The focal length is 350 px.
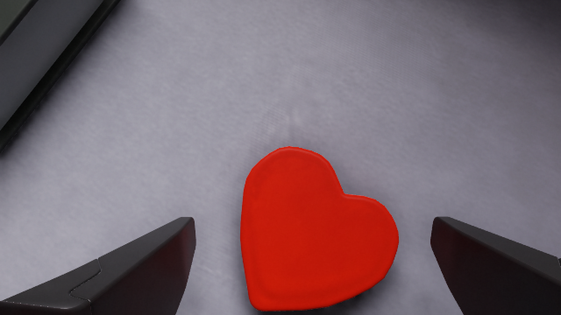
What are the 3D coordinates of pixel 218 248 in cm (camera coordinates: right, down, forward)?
(-2.3, 3.5, 13.3)

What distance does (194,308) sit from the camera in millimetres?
129

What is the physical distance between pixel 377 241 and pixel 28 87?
0.145 meters

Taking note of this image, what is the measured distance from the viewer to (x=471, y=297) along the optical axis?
3.53 inches

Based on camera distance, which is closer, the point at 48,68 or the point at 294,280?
the point at 294,280

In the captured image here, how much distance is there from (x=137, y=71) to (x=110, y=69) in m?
0.012

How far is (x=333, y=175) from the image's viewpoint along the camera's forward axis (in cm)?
12.2

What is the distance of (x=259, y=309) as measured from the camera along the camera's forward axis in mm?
114

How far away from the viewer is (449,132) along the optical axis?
0.141 metres

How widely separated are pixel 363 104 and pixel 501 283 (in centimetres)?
8.3

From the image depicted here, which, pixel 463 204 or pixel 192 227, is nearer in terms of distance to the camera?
pixel 192 227

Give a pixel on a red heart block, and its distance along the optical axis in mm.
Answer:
(315, 251), 118 mm

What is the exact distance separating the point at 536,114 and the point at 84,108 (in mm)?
185

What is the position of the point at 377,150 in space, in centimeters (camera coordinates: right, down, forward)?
(3.9, -0.3, 14.0)

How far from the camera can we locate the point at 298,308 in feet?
0.375

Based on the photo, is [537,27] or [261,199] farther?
[537,27]

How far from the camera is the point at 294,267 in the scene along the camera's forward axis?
4.59 inches

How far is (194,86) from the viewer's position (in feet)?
0.478
